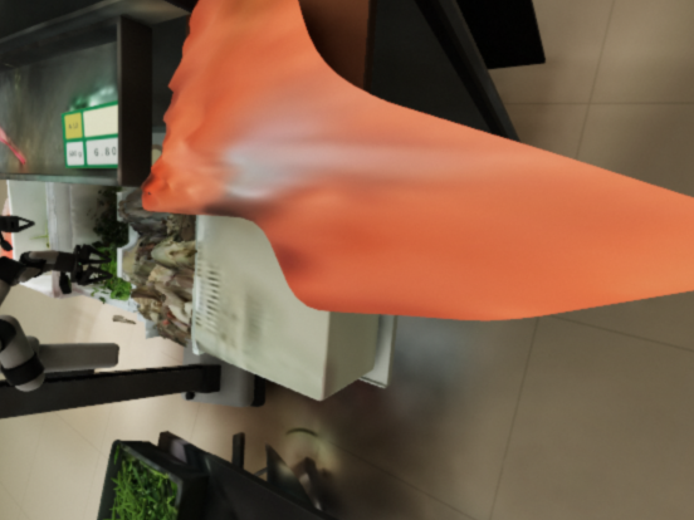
Which is the far one, the spot at (348,518) or the spot at (209,440)? Tell me briefly. Probably the spot at (209,440).
Looking at this photo, is the spot at (194,506) or the spot at (392,467) farther from where the picture was taken? Tell me briefly. The spot at (392,467) is the more distant one.
distance from camera to the spot at (402,88), in metres? Tell me briefly. Close to 1.24 m.
